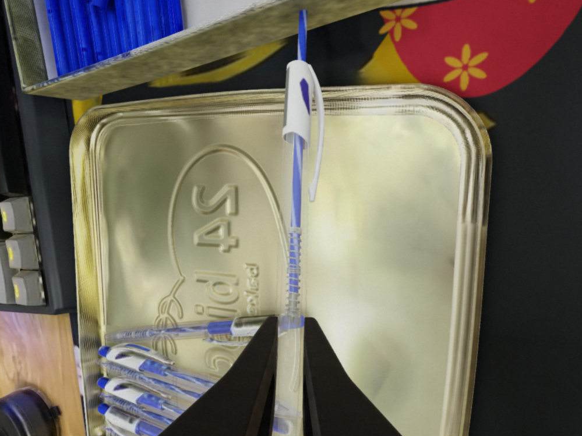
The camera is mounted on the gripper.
Q: Along the viewing direction, how far away is the pen at (292, 201)? No need to be exact. Tell me briefly.
A: The camera is 11cm from the pen at (292, 201).
Q: Along the viewing direction, how far away is the blue cylinder at (53, 17)? No need to be exact. Tell me briefly.
A: It's about 20cm away.
Q: Where along the depth axis is point (325, 322), counting from the camera? No need to be exact. Tell me briefly.
A: It's roughly 17cm from the lens.
Q: point (579, 433) or point (104, 271) nearer to camera
Tell me briefly.
A: Point (579, 433) is nearer the lens.
Q: Give me the range from the camera to point (208, 150). No need to be exact. Tell me briefly.
A: I'd estimate 18cm.
Q: At what distance from the camera does point (140, 145) appear? No need to be exact. Tell me briefly.
A: Around 20cm.
Q: Tell me how far it is between the pen at (292, 201) and the blue cylinder at (53, 17). No need to be exact. Tell me briefly.
A: Around 19cm.
